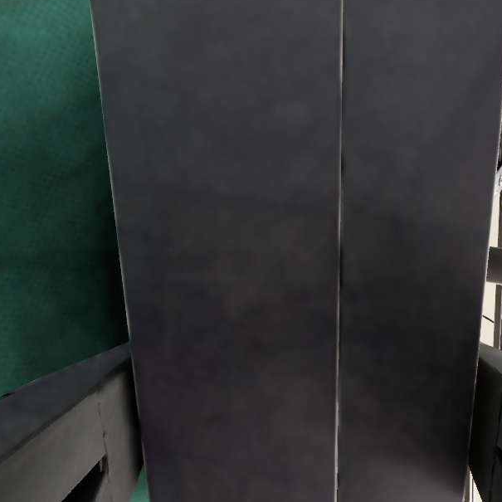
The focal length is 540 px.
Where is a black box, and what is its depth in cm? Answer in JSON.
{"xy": [309, 303], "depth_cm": 7.6}
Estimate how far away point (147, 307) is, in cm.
7.7
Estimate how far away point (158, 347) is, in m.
0.079
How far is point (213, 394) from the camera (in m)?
0.081
